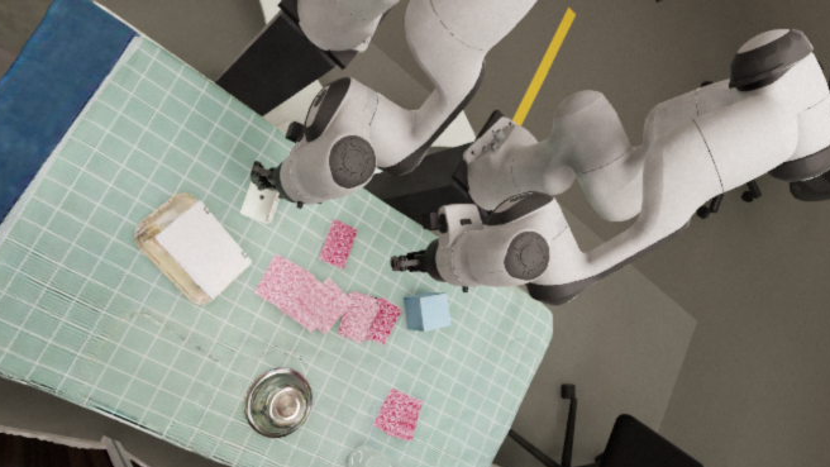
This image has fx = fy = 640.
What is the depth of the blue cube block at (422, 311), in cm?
136.5
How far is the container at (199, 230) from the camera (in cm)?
107.4
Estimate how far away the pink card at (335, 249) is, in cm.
131.0
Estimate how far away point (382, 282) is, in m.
1.34
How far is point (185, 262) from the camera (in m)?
1.08
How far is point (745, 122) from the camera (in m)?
0.83
